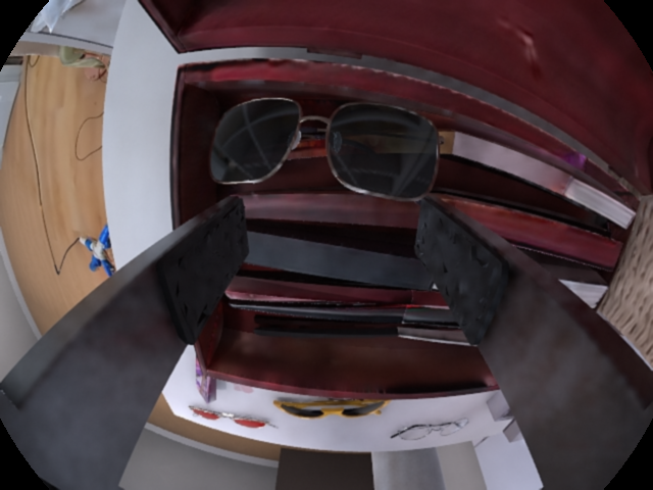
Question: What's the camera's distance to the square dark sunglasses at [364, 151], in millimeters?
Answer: 114

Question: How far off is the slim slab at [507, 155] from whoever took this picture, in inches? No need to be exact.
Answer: 5

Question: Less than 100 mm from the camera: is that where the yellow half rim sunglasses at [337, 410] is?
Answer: No.

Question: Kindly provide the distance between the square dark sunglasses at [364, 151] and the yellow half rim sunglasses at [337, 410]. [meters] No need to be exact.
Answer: 0.28

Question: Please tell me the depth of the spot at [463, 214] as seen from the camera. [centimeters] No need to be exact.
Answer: 7

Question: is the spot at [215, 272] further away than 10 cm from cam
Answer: No.

